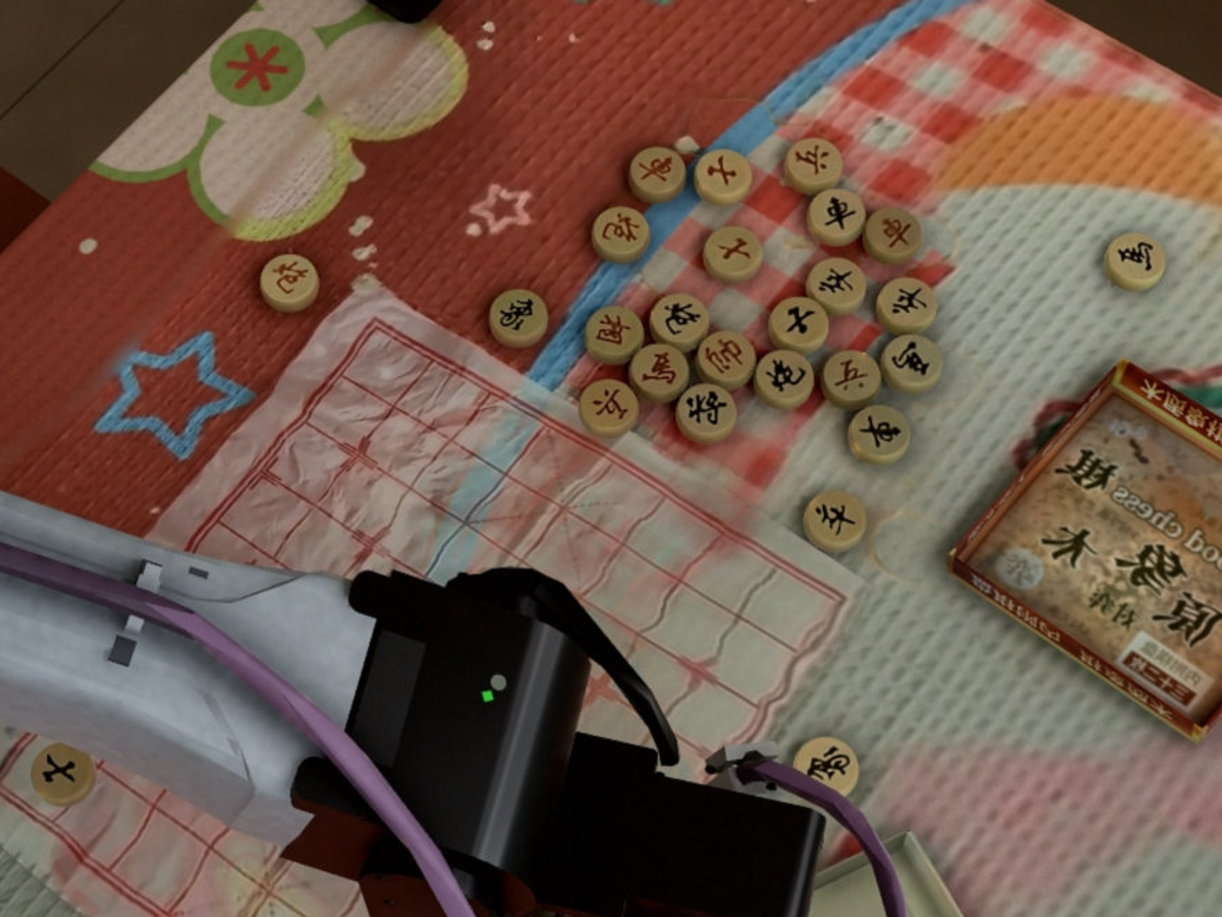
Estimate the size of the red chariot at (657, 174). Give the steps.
True size ≈ 2.8 cm
Edge pixels: (657, 146), (657, 203)
Size in pixels = 203 − 146 = 57 px
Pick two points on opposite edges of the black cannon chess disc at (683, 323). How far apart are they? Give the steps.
True size ≈ 2.7 cm
Edge pixels: (652, 310), (707, 333)
Size in pixels = √((707 − 652)² + (333 − 310)²) = 60 px
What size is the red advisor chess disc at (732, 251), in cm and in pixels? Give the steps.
True size ≈ 2.7 cm
Edge pixels: (732, 226), (732, 284)
Size in pixels = 284 − 226 = 58 px
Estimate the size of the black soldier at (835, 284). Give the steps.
True size ≈ 2.7 cm
Edge pixels: (816, 265), (857, 306)
Size in pixels = √((857 − 816)² + (306 − 265)²) = 58 px
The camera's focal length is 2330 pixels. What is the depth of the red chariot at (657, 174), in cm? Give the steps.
Depth = focal length × true size / size in pixels = 2330 × 2.8 / 57 = 114.5 cm
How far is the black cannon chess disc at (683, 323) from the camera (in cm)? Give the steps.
Depth = focal length × true size / size in pixels = 2330 × 2.7 / 60 = 104.8 cm
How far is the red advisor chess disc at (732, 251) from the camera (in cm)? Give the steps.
Depth = focal length × true size / size in pixels = 2330 × 2.7 / 58 = 108.5 cm
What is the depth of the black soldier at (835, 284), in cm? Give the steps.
Depth = focal length × true size / size in pixels = 2330 × 2.7 / 58 = 108.5 cm
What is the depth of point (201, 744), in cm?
57.2
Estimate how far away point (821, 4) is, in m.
1.121
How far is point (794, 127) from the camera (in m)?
1.091
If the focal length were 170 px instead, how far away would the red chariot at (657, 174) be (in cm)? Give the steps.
Depth = focal length × true size / size in pixels = 170 × 2.8 / 57 = 8.4 cm
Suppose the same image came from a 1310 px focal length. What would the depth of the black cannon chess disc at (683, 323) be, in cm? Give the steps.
Depth = focal length × true size / size in pixels = 1310 × 2.7 / 60 = 59.0 cm
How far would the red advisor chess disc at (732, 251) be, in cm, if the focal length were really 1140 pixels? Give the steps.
Depth = focal length × true size / size in pixels = 1140 × 2.7 / 58 = 53.1 cm
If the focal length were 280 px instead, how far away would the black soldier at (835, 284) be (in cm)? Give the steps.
Depth = focal length × true size / size in pixels = 280 × 2.7 / 58 = 13.0 cm
